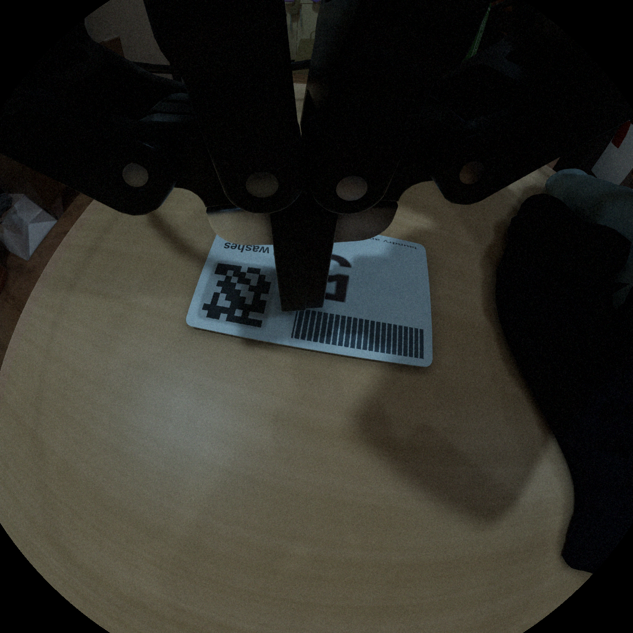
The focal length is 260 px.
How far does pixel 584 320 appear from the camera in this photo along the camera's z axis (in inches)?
2.57

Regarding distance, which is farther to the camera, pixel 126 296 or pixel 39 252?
pixel 39 252

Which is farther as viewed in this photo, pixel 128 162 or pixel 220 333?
pixel 220 333

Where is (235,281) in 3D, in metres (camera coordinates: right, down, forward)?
(-0.029, -0.013, 0.090)

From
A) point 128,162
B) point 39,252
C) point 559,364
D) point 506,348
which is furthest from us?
point 39,252

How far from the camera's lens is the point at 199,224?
105 mm

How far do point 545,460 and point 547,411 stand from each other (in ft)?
0.071

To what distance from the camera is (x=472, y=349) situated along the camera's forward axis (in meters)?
0.086

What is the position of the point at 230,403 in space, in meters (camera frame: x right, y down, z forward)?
(-0.026, 0.027, 0.074)

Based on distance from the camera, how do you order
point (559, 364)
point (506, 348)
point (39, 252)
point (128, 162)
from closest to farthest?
point (128, 162) → point (559, 364) → point (506, 348) → point (39, 252)

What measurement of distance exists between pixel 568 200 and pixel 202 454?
0.264 meters

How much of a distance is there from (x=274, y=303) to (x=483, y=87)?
8.6cm

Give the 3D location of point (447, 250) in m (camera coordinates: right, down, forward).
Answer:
(0.060, -0.030, 0.106)

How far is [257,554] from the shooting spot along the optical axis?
54 millimetres

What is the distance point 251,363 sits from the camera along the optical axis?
8.0cm

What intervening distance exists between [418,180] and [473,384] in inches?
2.93

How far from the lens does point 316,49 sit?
27mm

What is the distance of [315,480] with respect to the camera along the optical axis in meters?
0.066

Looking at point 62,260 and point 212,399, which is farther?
point 62,260

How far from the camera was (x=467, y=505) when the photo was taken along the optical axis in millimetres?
61

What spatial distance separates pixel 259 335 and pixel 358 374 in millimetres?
34

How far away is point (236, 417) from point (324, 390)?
0.093 ft

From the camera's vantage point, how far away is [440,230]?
0.367 ft
